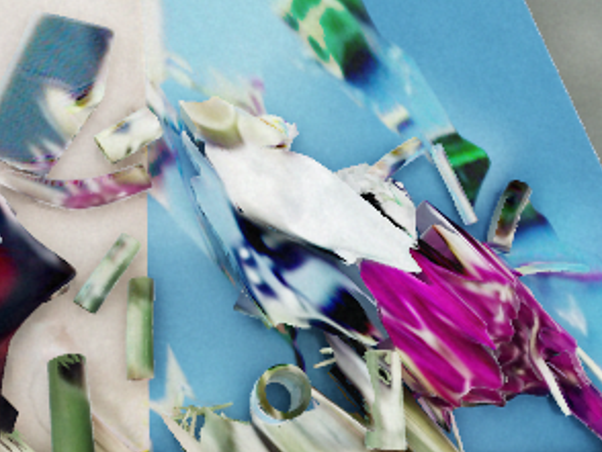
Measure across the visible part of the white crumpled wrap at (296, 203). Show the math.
Physical span: about 13.2 cm
Edge pixels: (231, 192), (415, 223)
Span in the image = sqrt((415 - 231)^2 + (223 - 192)^2) = 187 px
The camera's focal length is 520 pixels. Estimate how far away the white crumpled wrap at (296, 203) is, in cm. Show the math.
Depth = focal length * physical span / span in the image = 520 * 13.2 / 187 = 36.7 cm
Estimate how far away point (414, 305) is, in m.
0.33
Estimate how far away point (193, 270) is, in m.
0.38
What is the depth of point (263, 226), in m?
0.38
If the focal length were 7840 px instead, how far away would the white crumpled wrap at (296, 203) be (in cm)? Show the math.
Depth = focal length * physical span / span in the image = 7840 * 13.2 / 187 = 553.4 cm
